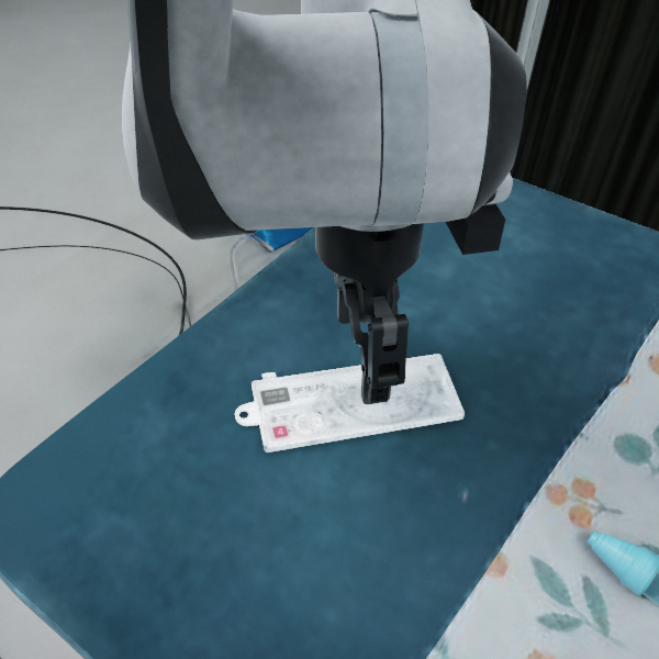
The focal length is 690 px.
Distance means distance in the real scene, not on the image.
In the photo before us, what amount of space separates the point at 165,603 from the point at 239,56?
38.0 centimetres

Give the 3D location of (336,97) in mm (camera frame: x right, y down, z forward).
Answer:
(3, -94, 280)

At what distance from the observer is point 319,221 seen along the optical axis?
319mm

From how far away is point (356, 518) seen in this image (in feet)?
1.766

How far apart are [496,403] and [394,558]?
0.181 metres

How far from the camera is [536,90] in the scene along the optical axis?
4.190 ft

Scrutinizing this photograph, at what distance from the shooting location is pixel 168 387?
2.067ft

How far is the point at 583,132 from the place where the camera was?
48.02 inches

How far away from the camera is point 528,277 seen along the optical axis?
2.449ft

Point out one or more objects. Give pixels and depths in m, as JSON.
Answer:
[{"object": "flat white rectangular package", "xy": [316, 405], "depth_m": 0.607}, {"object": "blue green toy tube", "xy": [646, 569], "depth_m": 0.480}]

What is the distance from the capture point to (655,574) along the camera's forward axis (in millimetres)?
477

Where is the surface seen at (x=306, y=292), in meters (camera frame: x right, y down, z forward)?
(-0.024, -0.039, 0.724)

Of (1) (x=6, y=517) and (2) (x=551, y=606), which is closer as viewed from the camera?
(2) (x=551, y=606)

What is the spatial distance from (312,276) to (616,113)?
2.320ft

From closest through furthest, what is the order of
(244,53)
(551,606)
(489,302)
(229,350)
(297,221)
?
1. (244,53)
2. (297,221)
3. (551,606)
4. (229,350)
5. (489,302)

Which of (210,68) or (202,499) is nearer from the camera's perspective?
(210,68)

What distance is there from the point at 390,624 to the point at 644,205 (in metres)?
0.942

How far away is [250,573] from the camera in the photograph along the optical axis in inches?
19.89
